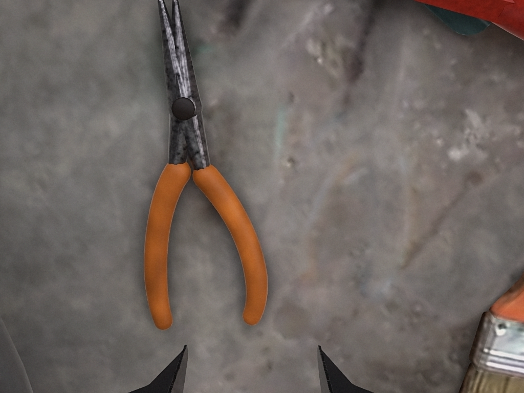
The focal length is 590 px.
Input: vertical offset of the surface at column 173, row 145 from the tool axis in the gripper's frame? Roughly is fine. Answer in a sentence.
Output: You'd move 4cm up.
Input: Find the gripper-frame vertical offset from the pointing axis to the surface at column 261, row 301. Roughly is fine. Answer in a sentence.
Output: It's 4cm down.
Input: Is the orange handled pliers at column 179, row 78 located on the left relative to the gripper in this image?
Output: yes
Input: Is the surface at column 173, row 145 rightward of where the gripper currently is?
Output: no
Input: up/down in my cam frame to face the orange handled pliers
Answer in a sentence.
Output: Nudge it up.
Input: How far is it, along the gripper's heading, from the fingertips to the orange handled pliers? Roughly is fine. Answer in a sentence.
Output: I'd say 12cm.
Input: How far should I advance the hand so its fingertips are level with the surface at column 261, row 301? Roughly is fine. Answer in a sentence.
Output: I'd say 11cm.
